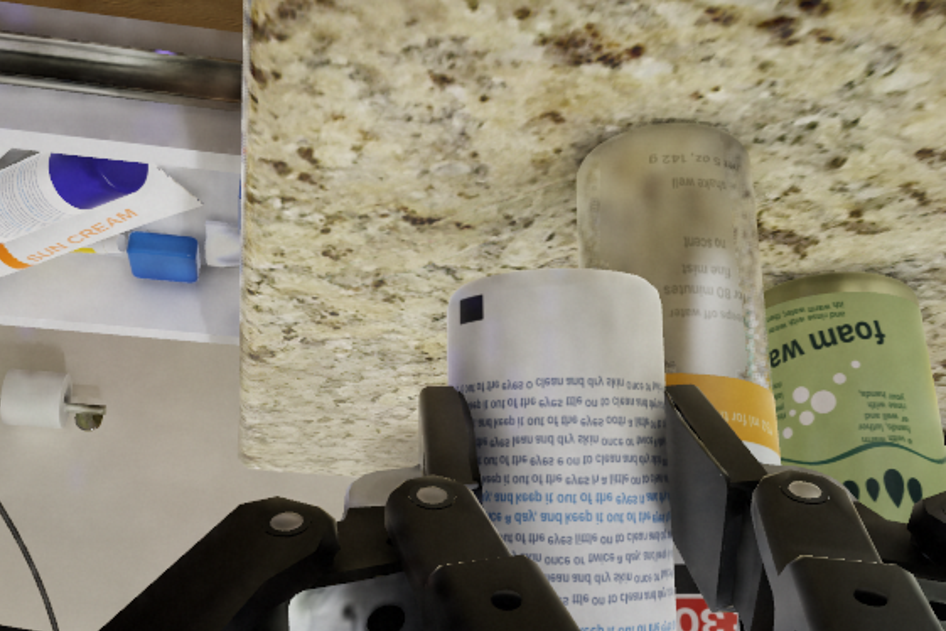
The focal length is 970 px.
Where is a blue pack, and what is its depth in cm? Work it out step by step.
Position in the image: (184, 262)
Endpoints: (126, 253), (200, 260)
Size in pixels = √((200 - 126)² + (260 - 253)²) = 74 px
True size ≈ 4.6 cm
Depth = focal length × true size / size in pixels = 970 × 4.6 / 74 = 60.3 cm
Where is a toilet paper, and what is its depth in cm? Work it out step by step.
Position in the image: (39, 392)
Endpoints: (33, 426), (38, 371)
Size in pixels = √((38 - 33)² + (426 - 371)²) = 55 px
True size ≈ 9.7 cm
Depth = focal length × true size / size in pixels = 970 × 9.7 / 55 = 171.1 cm
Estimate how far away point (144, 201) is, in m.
0.560
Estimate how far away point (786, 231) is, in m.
0.339
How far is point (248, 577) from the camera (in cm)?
10.7
